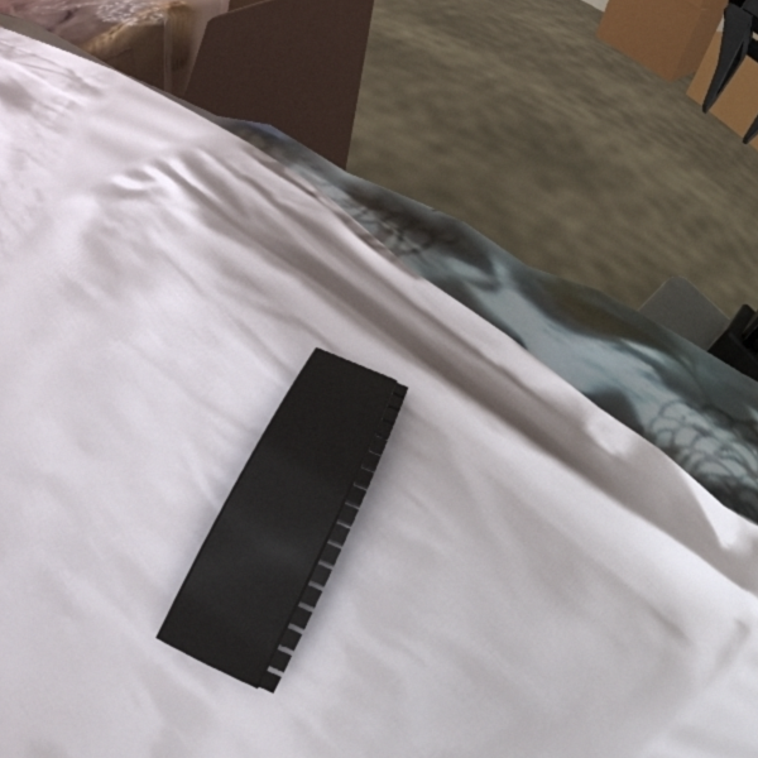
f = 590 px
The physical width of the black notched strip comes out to 3.3 centimeters.
